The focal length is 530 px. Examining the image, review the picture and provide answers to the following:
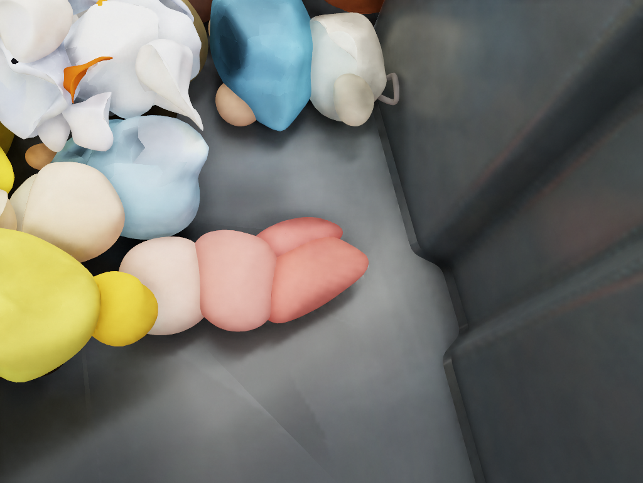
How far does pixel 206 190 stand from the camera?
175 millimetres

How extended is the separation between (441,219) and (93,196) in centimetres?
9.6

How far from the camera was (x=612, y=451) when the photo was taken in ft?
0.332

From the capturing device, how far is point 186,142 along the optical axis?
136mm

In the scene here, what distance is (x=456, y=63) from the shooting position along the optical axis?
0.141 metres

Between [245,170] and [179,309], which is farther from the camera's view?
[245,170]

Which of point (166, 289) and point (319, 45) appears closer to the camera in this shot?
point (166, 289)

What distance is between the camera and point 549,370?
4.59 inches

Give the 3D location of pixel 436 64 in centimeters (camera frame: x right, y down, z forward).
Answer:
(3.3, -5.1, 15.1)

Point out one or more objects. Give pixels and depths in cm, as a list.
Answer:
- coral plush rabbit (265, 261): 14.2 cm
- blue plush toy (262, 82): 16.4 cm

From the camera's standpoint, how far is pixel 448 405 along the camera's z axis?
158 millimetres

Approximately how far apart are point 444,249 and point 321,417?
64mm

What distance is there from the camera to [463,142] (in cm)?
14.2

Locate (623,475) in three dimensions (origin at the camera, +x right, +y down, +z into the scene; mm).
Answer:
(56, 44, 99)

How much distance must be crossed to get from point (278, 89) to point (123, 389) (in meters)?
0.099

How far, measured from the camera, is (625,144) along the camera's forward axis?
0.104 meters

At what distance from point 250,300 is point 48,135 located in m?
0.066

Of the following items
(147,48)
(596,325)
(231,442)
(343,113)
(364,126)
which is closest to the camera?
(596,325)
